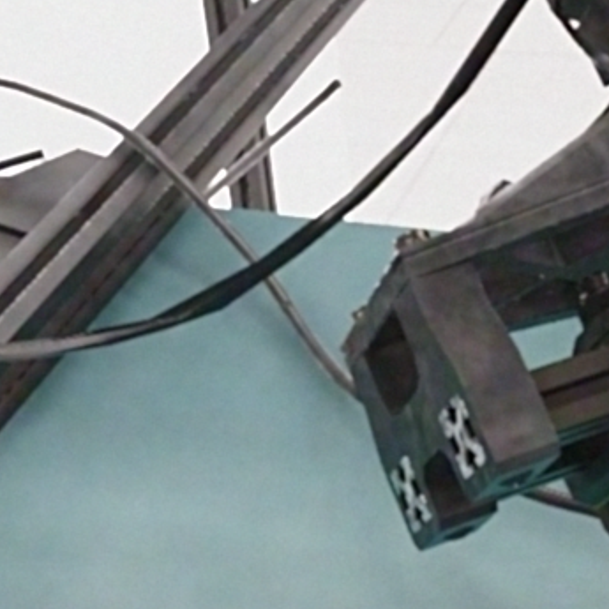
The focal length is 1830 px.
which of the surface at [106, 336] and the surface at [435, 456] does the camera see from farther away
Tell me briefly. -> The farther one is the surface at [106, 336].
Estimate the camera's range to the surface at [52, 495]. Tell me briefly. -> Approximately 0.406 meters.
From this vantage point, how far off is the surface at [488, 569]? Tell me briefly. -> About 0.369 meters from the camera.
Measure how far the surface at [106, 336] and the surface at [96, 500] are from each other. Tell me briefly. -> I get 0.089 meters.
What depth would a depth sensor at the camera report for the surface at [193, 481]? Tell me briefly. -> I'd say 0.405 meters.
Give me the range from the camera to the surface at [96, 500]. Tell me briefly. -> Roughly 0.403 meters.
